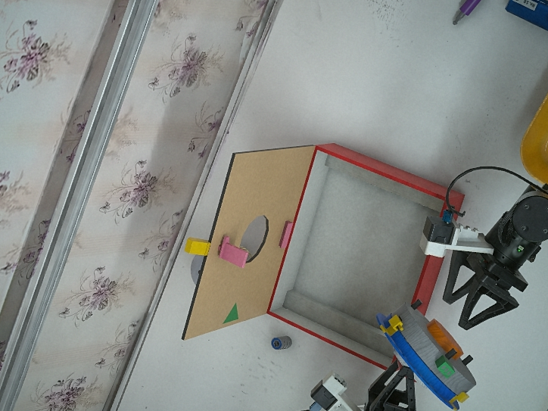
spatial distance the blue disc at x=441, y=389 to the housing at x=419, y=334: 0.08 m
closer one (the blue disc at x=441, y=389, pixel x=411, y=257): The blue disc at x=441, y=389
spatial distance pixel x=533, y=111 to pixel x=449, y=130: 0.14 m
pixel x=492, y=347 z distance from camera: 1.96 m
